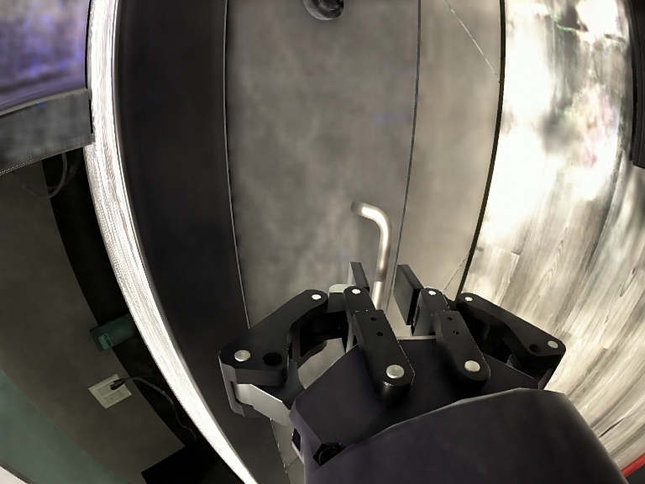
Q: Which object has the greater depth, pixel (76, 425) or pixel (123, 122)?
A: Pixel (76, 425).
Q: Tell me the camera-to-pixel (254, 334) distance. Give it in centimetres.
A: 9.1 centimetres.
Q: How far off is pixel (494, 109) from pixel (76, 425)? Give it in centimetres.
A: 151.2 centimetres.
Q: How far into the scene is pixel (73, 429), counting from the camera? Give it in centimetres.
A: 49.3 centimetres.
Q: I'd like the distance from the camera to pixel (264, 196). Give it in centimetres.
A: 11.6 centimetres.
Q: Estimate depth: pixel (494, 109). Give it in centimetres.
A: 52.2 centimetres.
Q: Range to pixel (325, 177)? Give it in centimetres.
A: 14.3 centimetres.
